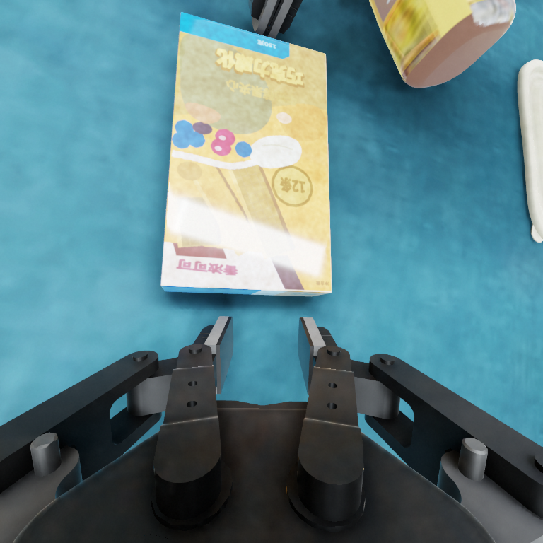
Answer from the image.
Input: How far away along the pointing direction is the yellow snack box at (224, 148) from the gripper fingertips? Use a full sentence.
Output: The fingertips would come level with the yellow snack box at (224, 148) after a forward move of 2.2 centimetres.
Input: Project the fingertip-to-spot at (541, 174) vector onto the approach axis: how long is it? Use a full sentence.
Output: Measured along the approach axis, the fingertips are short of the spot at (541, 174) by 12.9 centimetres.
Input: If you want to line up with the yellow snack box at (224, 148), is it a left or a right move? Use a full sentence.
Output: Relative to the gripper, the yellow snack box at (224, 148) is on the left.
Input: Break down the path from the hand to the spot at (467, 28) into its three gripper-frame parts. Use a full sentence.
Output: Measured from the fingertips in the gripper frame, the spot at (467, 28) lies 12.6 centimetres right, 17.7 centimetres up and 6.7 centimetres forward.
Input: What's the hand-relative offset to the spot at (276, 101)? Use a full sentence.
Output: The three-part move needed to put the fingertips on the spot at (276, 101) is 0.6 centimetres right, 12.7 centimetres up and 4.2 centimetres forward.
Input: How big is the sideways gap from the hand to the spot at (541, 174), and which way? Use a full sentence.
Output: The lateral offset of the spot at (541, 174) from the gripper fingertips is 24.5 centimetres right.
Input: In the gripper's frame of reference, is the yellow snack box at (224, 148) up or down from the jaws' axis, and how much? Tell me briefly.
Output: You'd move 9.7 centimetres up.
